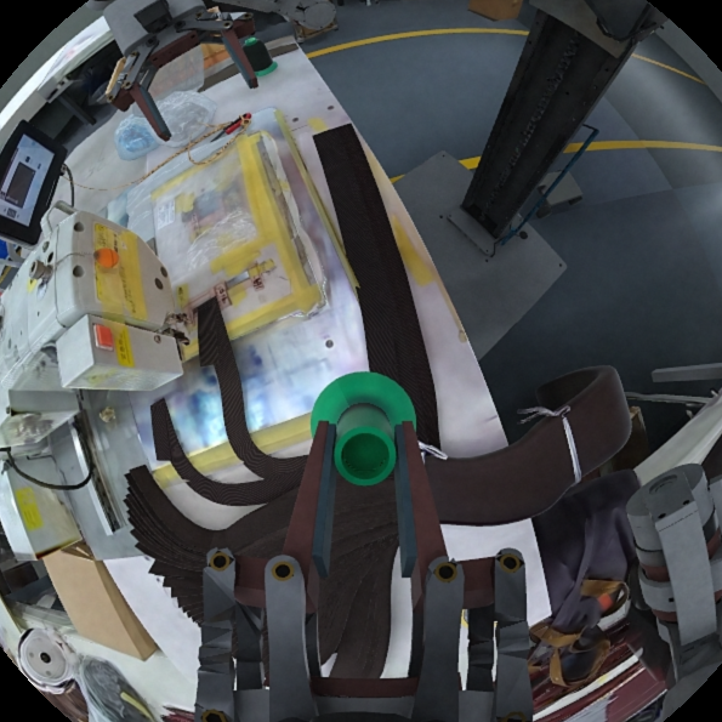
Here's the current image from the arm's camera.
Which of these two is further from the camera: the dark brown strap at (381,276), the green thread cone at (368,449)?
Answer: the dark brown strap
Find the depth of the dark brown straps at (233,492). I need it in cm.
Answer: 40.6cm
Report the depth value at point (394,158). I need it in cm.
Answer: 129.0cm
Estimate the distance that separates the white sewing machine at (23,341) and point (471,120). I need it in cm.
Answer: 191.0cm
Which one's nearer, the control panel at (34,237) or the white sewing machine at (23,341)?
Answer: the white sewing machine
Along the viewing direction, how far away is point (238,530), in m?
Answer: 0.381m
